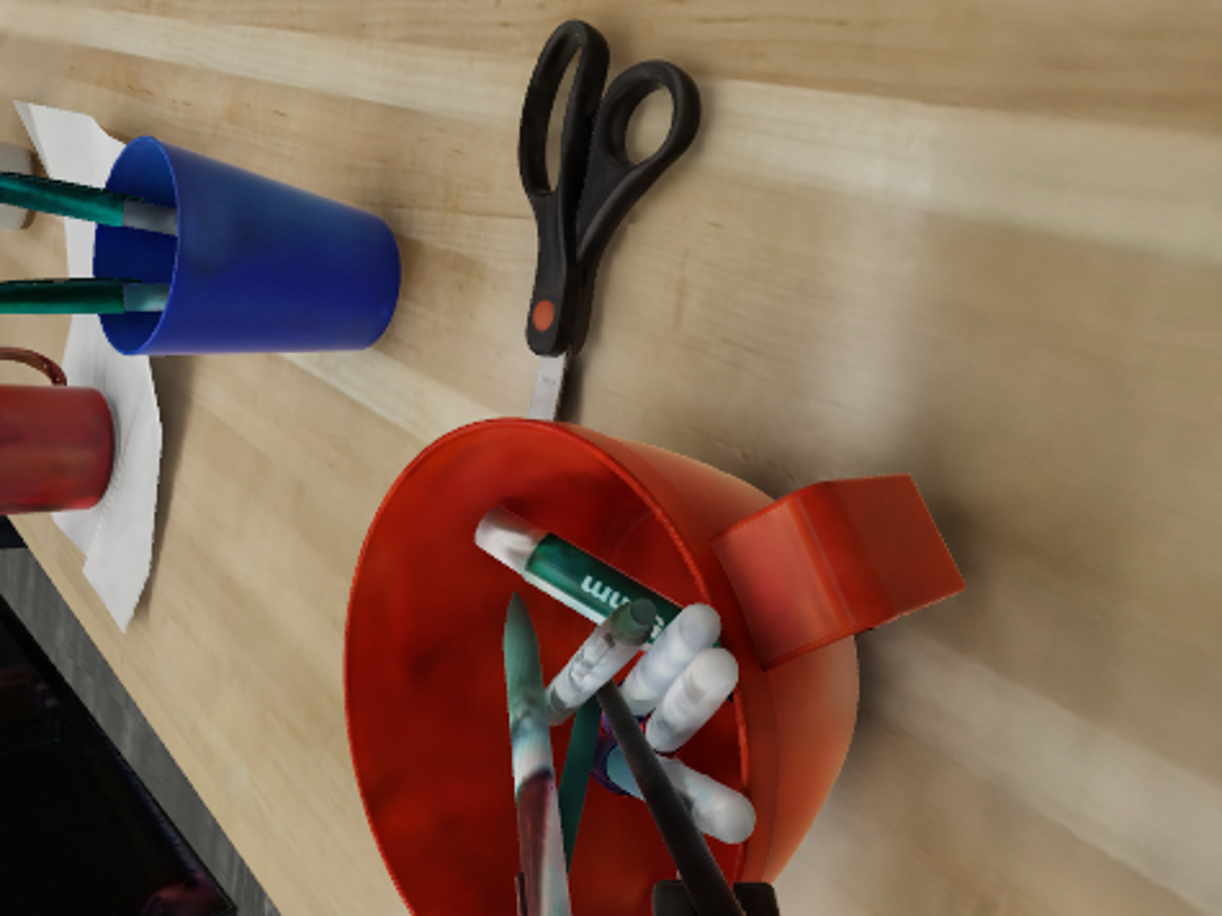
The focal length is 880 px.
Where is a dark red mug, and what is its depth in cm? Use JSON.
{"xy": [42, 425], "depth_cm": 54.1}
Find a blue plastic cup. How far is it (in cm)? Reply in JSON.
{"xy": [315, 274], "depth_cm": 34.4}
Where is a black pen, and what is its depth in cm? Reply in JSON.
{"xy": [665, 804], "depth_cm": 16.1}
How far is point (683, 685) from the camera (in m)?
0.16
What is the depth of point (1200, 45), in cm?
19.2
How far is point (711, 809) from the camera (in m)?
0.15
